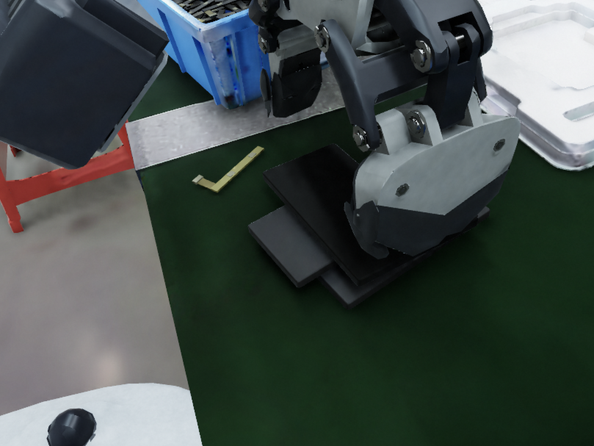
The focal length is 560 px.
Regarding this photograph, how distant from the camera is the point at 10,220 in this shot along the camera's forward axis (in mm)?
1352

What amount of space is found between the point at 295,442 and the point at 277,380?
2.4cm

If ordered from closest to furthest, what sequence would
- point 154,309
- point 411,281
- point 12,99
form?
1. point 12,99
2. point 411,281
3. point 154,309

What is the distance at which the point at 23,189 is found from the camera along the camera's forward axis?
131.5 centimetres

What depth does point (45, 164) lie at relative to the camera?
1560 millimetres

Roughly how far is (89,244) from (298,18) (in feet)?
4.037

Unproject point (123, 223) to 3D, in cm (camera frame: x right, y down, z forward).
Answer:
(-41.7, -0.2, 135.3)

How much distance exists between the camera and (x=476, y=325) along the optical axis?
219 millimetres

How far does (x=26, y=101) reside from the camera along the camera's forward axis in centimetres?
11.1

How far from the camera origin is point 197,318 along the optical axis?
23.7cm

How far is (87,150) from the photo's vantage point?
0.124m

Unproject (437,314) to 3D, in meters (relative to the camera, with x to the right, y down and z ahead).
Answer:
(0.055, 0.036, 0.224)

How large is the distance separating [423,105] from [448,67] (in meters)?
0.019

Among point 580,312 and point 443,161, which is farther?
point 580,312

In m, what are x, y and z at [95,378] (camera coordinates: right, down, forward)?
(-0.372, 0.286, 1.065)

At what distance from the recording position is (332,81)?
1.158 feet

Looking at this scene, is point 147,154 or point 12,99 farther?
point 147,154

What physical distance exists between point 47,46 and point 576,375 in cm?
19.4

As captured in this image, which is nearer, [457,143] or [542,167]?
[457,143]

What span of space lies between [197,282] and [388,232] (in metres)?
0.102

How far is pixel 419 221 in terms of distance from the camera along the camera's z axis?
0.190 metres

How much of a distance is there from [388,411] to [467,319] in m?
0.049

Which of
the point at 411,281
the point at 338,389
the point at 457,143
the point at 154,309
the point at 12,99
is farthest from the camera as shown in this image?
the point at 154,309
